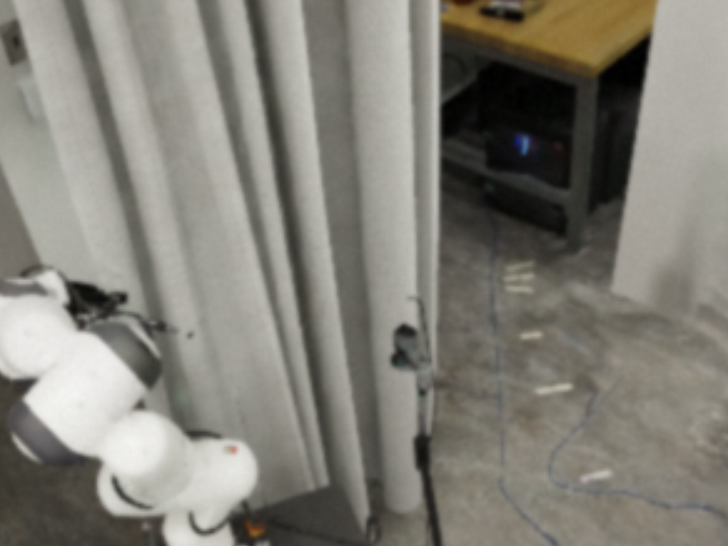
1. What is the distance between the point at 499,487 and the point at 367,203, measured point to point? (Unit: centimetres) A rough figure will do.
119 cm
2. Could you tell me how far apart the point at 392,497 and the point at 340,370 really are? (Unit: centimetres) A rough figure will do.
70 cm
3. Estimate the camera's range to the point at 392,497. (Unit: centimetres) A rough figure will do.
283 cm
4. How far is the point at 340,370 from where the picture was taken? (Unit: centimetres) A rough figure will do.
230 cm
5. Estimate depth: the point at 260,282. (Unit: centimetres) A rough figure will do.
198 cm
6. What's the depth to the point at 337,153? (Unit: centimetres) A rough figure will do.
224 cm
